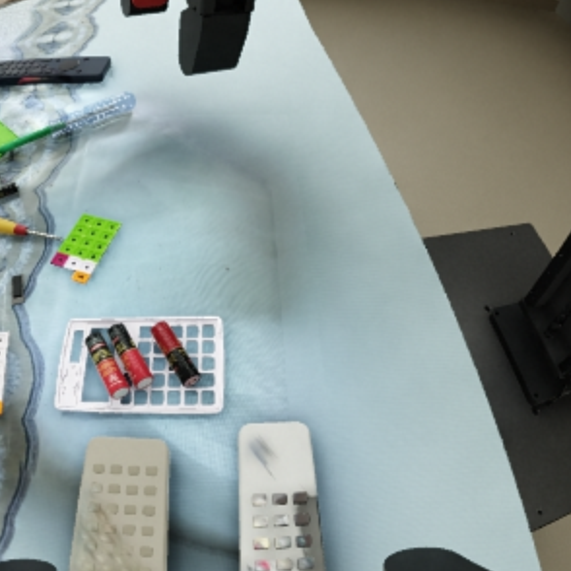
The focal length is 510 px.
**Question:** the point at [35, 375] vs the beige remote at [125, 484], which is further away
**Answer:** point at [35, 375]

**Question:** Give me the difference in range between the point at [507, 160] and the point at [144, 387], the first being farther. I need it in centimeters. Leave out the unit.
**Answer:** 138.2

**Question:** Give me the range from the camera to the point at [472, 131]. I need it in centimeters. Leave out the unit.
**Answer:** 178.6

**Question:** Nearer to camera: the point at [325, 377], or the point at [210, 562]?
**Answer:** point at [210, 562]

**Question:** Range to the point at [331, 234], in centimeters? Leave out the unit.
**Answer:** 41.8

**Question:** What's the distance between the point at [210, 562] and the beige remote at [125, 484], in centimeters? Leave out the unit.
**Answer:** 6.7

